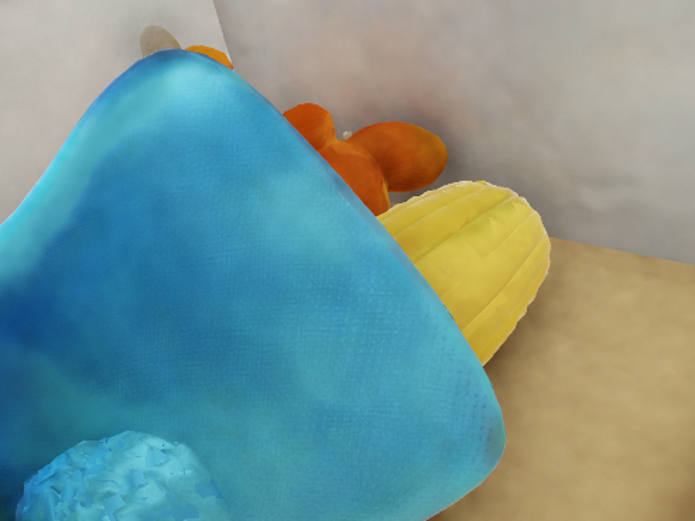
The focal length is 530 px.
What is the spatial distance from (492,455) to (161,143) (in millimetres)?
47

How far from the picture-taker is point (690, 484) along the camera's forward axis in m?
0.078

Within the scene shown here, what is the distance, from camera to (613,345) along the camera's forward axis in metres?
0.098

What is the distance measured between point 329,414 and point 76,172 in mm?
38

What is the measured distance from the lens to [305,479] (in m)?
0.058

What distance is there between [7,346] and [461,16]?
95 mm

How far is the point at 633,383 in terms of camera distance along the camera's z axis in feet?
0.300

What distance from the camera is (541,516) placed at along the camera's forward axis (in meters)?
0.079

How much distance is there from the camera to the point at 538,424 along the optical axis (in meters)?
0.090

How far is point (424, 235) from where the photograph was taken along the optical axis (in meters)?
0.082

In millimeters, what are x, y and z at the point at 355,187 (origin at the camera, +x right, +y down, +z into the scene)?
(0, -14, 104)

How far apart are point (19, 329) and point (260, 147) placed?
37 millimetres

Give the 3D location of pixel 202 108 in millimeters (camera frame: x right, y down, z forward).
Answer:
(-15, -16, 52)

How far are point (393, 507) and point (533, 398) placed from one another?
0.043 meters

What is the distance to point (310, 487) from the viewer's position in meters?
0.058

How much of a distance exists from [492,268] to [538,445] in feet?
0.092

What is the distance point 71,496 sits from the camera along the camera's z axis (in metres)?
0.056

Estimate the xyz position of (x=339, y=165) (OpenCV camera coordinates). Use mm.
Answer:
(-3, -18, 105)
